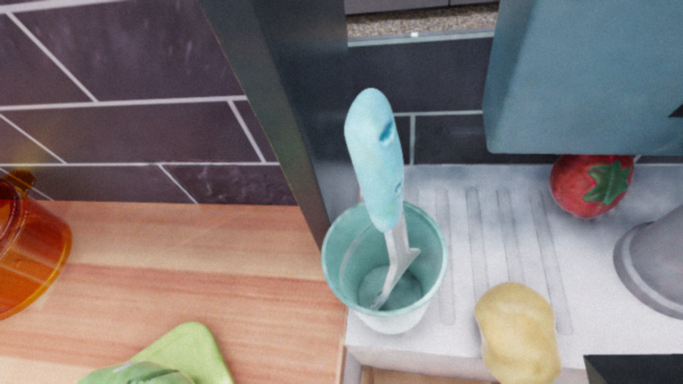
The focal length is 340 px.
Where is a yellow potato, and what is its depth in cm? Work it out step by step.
Position in the image: (505, 322)
Endpoints: (482, 339), (555, 328)
Size in the image = √((555 - 482)² + (339 - 328)²) = 74 px
Physical size ≈ 3.0 cm
Distance from the camera = focal length · physical size / size in the image = 340 · 3.0 / 74 = 13.8 cm
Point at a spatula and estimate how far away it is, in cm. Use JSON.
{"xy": [368, 119], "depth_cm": 7.3}
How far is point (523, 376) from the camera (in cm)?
13.7
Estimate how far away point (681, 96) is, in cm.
11.9
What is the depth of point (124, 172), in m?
0.217
